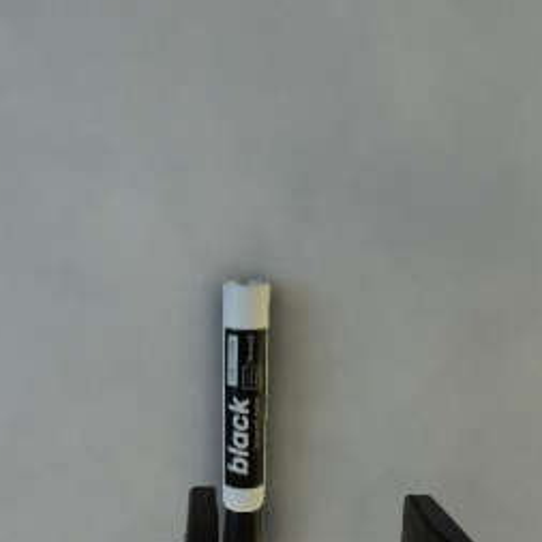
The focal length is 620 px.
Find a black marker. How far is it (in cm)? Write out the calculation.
Position in the image: (251, 438)
Edges: (246, 281), (246, 512)
Size in the image = 512 - 281 = 231 px
Physical size ≈ 9.2 cm
Depth = focal length · physical size / size in the image = 620 · 9.2 / 231 = 24.7 cm
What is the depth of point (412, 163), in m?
0.267
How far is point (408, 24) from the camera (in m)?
0.265
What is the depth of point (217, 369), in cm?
26.2
